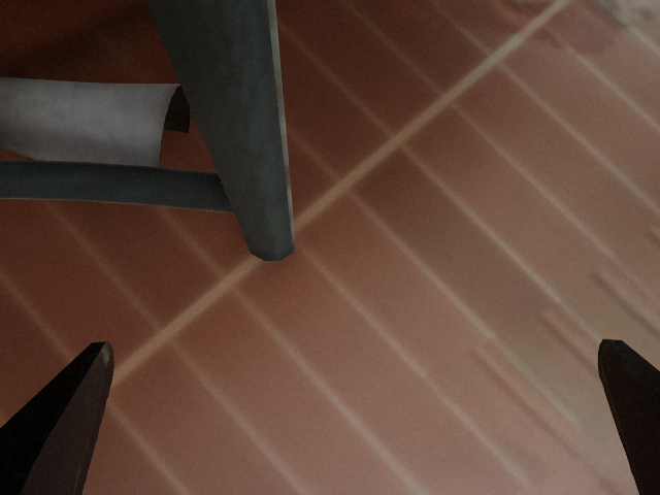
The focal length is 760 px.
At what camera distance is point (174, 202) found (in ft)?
1.110

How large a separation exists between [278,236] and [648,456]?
25.8cm

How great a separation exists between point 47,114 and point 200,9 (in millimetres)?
175

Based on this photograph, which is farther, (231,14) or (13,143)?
(13,143)

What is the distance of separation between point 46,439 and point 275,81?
17.7 centimetres

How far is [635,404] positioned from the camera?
0.392 feet

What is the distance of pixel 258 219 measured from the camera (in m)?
0.339

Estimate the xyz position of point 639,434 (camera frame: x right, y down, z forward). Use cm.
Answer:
(4.8, 2.9, 11.8)

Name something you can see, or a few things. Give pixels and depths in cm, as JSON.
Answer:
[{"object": "blue-grey stool", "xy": [241, 44], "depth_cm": 23.2}]

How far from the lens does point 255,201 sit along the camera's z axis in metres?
0.324

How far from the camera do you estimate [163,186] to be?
13.22 inches

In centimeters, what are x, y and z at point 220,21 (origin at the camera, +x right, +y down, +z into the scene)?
(-3.2, -6.6, 22.0)

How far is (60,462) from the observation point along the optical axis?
109 millimetres

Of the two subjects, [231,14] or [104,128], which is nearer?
[231,14]

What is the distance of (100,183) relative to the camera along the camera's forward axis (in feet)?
1.095

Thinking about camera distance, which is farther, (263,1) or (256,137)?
(256,137)

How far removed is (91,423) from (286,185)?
20.8 centimetres

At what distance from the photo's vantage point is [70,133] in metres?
0.363
